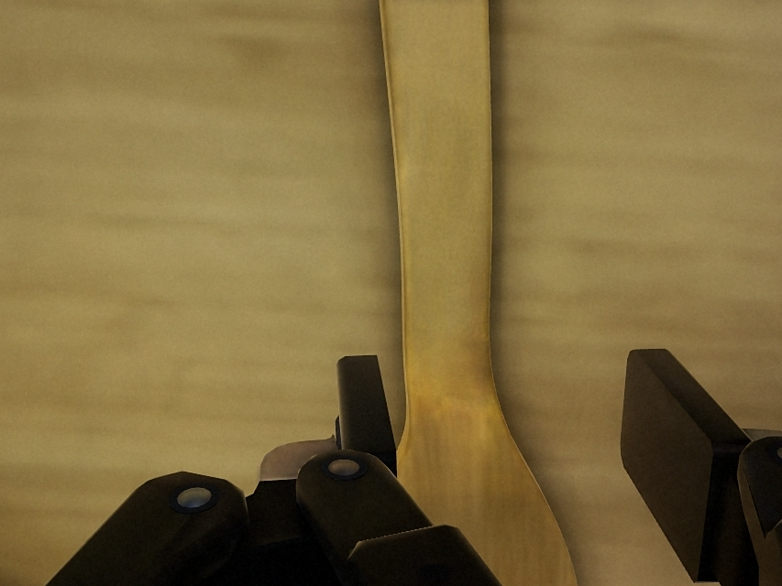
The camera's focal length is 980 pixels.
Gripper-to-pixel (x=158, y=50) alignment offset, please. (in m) Move the gripper 0.065 m left and 0.053 m up.
